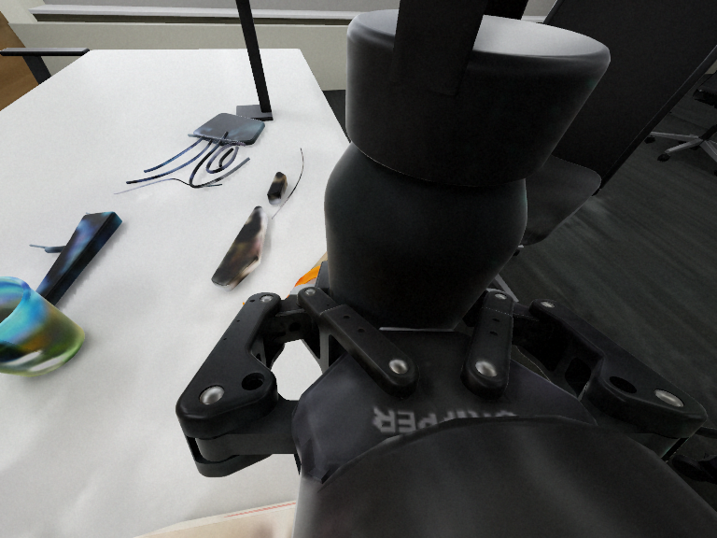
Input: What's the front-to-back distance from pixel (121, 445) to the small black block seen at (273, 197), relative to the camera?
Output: roughly 7.5 inches
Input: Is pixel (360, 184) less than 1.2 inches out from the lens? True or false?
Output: false
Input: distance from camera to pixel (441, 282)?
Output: roughly 3.0 inches
